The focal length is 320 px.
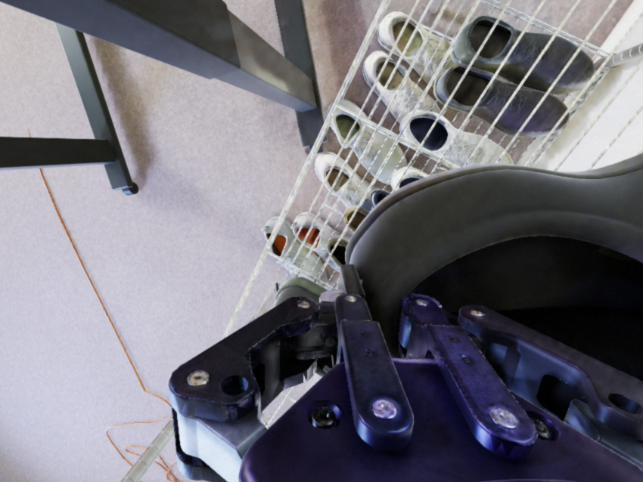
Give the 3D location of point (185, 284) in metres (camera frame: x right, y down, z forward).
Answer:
(-0.570, 0.182, 1.288)

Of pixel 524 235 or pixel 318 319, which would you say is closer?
pixel 318 319

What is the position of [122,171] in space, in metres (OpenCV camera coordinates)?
(-0.725, -0.254, 1.114)

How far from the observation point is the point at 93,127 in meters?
1.09

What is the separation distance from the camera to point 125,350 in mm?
1471

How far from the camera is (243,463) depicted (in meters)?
0.06

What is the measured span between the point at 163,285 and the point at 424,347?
1415 mm

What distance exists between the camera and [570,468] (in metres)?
0.07

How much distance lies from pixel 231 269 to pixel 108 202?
23.25 inches

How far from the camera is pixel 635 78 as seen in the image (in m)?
0.63

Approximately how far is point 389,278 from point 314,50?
3.238ft

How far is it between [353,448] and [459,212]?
0.393 feet

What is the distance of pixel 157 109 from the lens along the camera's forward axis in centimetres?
109.3

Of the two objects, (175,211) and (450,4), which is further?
(175,211)

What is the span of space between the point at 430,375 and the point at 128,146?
1.37 metres

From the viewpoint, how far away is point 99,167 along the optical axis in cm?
121.5

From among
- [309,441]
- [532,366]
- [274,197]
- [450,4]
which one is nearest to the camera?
[309,441]

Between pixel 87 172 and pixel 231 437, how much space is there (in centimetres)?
152.6

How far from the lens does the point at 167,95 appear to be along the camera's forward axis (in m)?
1.07

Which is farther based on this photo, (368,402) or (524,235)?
(524,235)

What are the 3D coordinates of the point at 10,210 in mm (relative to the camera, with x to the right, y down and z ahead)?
(-1436, -141, 1387)

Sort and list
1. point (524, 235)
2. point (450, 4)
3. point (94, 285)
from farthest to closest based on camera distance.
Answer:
1. point (94, 285)
2. point (450, 4)
3. point (524, 235)

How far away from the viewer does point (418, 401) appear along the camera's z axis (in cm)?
8.0
